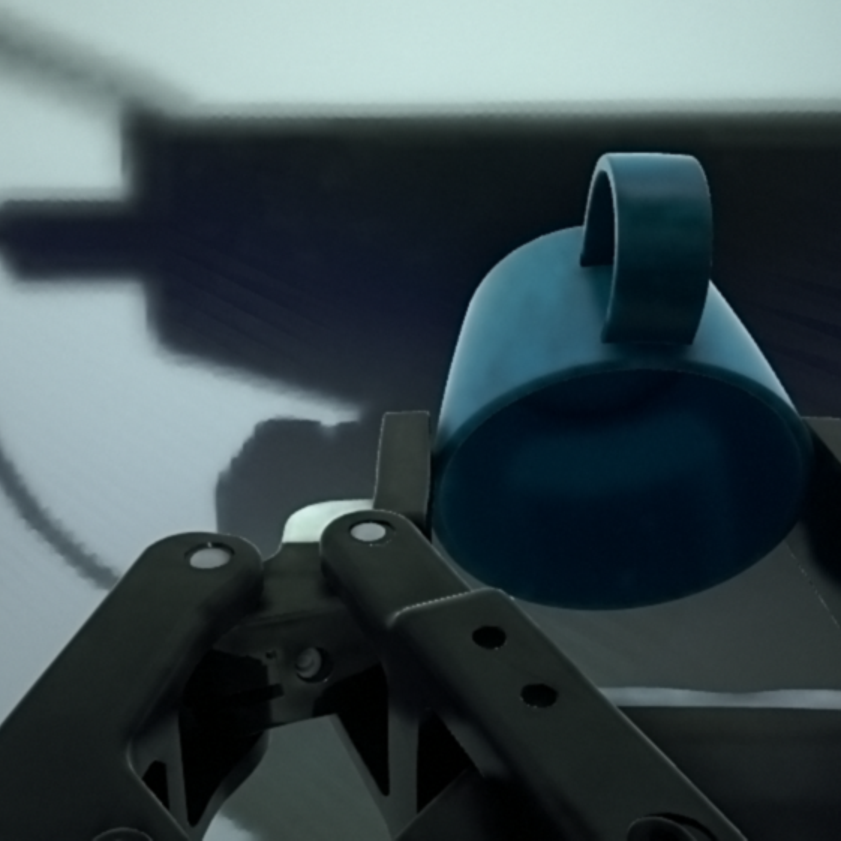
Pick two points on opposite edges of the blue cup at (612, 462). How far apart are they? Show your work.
Real size ≈ 6.5 cm
Edges: (525, 244), (669, 602)
Size in the image = √((669 − 525)² + (602 − 244)²) = 386 px
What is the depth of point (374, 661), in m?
0.122
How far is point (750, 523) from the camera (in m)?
0.169
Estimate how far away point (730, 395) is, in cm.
17.8
